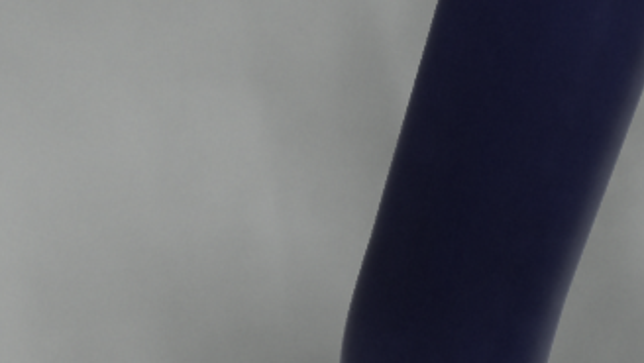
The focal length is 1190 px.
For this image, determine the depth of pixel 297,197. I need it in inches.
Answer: 10.3
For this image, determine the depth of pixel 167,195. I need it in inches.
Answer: 11.3
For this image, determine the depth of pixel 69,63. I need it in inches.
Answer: 11.7
